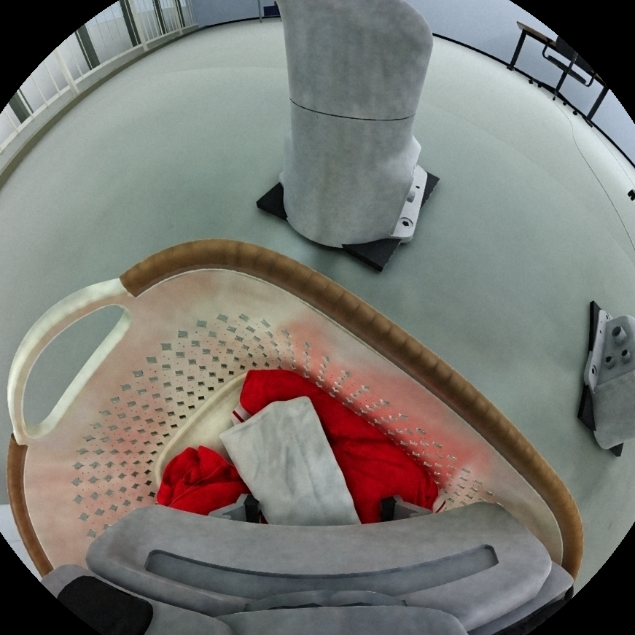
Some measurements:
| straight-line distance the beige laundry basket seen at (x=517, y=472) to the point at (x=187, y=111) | 79.6cm |
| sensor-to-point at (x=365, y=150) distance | 17.2cm |
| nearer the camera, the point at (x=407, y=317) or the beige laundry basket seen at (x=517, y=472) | the beige laundry basket seen at (x=517, y=472) |
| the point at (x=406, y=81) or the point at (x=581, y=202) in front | the point at (x=406, y=81) |
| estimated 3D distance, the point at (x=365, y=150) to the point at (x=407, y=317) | 16.0cm |
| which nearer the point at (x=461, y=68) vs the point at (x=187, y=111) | the point at (x=187, y=111) |
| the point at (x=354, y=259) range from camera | 27.2cm |
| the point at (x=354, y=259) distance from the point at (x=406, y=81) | 18.5cm |
